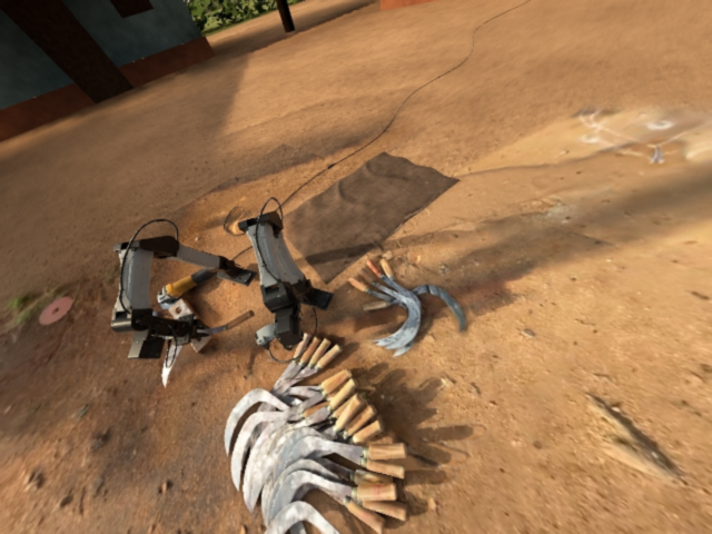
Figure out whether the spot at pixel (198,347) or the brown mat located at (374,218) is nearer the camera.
spot at pixel (198,347)
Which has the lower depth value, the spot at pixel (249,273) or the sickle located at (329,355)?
sickle located at (329,355)
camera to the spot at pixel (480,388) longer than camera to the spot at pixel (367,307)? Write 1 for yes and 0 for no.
0
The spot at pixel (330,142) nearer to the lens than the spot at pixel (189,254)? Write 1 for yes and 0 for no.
0
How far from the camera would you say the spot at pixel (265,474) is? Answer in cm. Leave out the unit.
63
